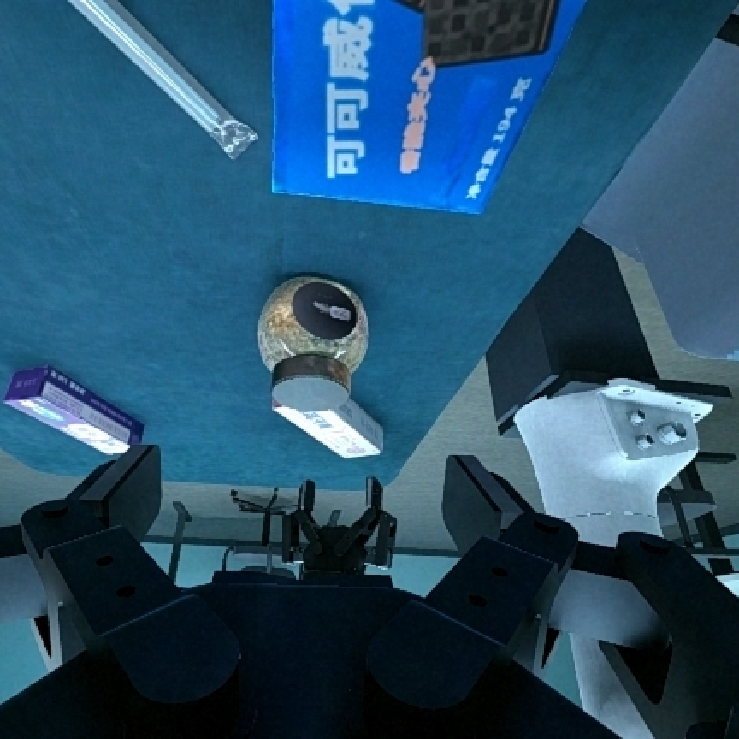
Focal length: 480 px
Relative to my gripper, is the clear plastic wrapped straw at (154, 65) on the left or the right?
Answer: Easy: left.
Straight-line distance, gripper fingertips to the surface at (440, 149)?
Answer: 0.136 m away.
What translation of the gripper, in its own frame, lands the fingertips on the surface at (308, 120)?
Answer: 0.002 m right, 0.116 m up and 0.057 m forward.
What's the range from the camera to the clear plastic wrapped straw?
Answer: It's 0.257 m away.
With depth held fixed, what translation aligns the gripper with the surface at (498, 168)?
Answer: 0.079 m right and 0.102 m up, then it's aligned.
Along the gripper's pointing direction, how far is the fingertip plane from the surface at (498, 168)?
Answer: Looks like 0.068 m.
